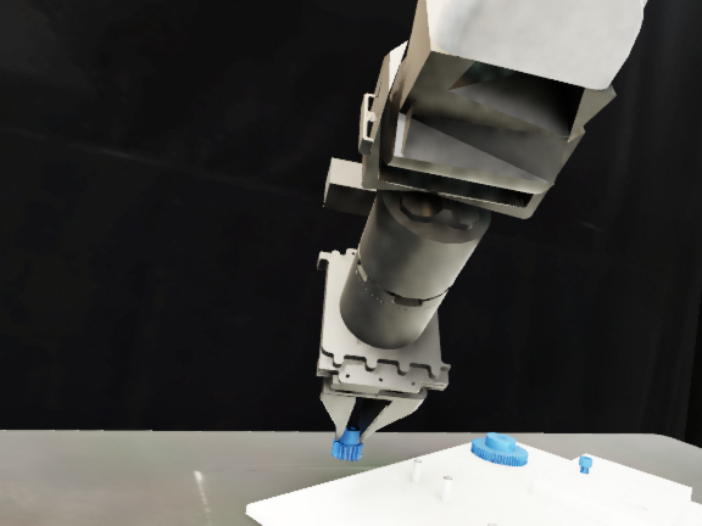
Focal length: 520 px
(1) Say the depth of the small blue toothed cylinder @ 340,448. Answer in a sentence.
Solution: The camera is 36.9 cm from the small blue toothed cylinder @ 340,448.
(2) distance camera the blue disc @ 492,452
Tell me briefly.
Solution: Approximately 54.5 cm.
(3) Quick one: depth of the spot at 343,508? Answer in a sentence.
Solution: The spot at 343,508 sits about 38.9 cm away.
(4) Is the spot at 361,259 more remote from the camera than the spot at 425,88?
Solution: Yes.
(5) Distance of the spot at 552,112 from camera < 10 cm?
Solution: No.
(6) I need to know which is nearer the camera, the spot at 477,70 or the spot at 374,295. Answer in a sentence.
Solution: The spot at 477,70 is closer to the camera.
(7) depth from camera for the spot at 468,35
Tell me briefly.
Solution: Maybe 15.8 cm.
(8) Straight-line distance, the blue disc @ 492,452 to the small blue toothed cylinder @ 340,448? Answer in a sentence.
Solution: My estimate is 24.7 cm.
